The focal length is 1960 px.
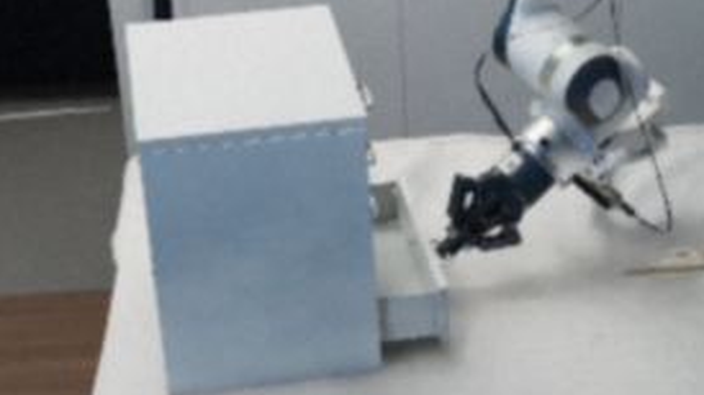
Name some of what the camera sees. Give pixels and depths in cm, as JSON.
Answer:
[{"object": "white drawer cabinet", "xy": [245, 229], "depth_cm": 226.8}]

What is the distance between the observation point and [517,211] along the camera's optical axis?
253.8 cm

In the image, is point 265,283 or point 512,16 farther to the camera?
point 512,16

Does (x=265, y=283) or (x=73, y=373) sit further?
(x=73, y=373)

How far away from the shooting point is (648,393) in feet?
7.576

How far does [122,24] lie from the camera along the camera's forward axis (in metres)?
3.536

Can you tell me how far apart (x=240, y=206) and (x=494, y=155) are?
0.732 metres

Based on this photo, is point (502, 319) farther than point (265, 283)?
Yes

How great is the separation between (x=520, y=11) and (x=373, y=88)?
3.591 ft

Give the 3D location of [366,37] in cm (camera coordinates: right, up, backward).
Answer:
(2.5, 28.8, -350.9)

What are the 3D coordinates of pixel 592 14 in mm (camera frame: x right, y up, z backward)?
(431, 330, -3498)

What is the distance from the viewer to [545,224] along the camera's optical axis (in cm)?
269.9

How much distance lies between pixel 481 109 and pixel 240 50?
4.011ft

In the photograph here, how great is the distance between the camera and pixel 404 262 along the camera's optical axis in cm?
256.5

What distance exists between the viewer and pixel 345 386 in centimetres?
236.3

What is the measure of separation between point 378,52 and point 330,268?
1265 mm

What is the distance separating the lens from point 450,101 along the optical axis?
3570 millimetres

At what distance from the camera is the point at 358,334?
2.356 m
